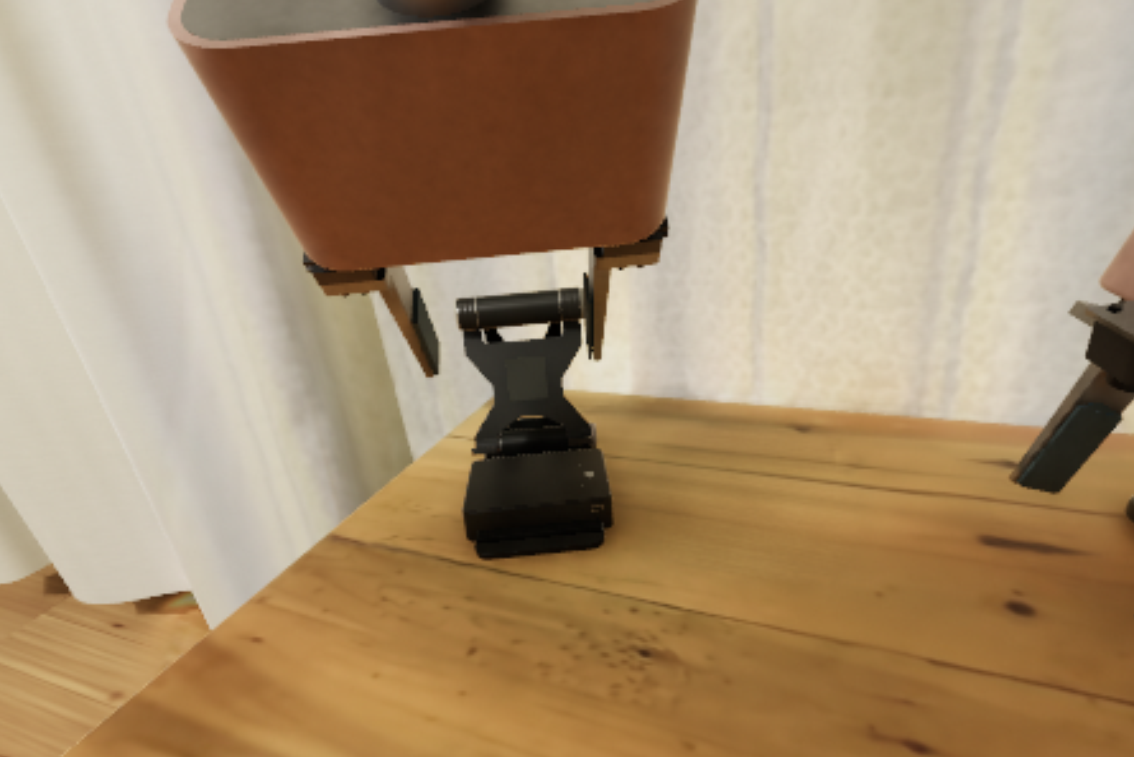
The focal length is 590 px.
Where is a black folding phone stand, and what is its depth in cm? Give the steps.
Position in the image: (508, 498)
Edge pixels: (515, 293), (541, 555)
Apparent span = sqrt((541 - 515)^2 + (555 - 293)^2) = 263 px
True span: about 16.9 cm
Distance from the camera = focal length * true span / apparent span = 590 * 16.9 / 263 = 37.9 cm
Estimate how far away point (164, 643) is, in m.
1.12
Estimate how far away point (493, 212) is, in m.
0.21
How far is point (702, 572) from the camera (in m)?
0.34
